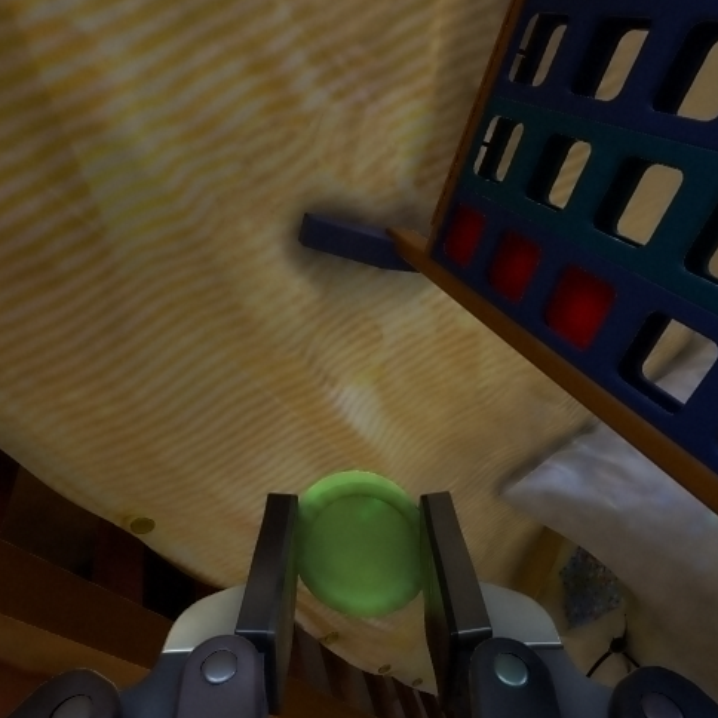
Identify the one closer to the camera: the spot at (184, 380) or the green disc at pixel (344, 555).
the green disc at pixel (344, 555)
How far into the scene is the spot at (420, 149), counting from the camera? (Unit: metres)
roughly 0.246 m
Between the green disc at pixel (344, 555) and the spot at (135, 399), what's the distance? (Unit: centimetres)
roughly 16.4 cm
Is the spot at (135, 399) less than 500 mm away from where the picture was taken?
yes
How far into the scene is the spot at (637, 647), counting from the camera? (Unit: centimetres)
roughly 71.8 cm
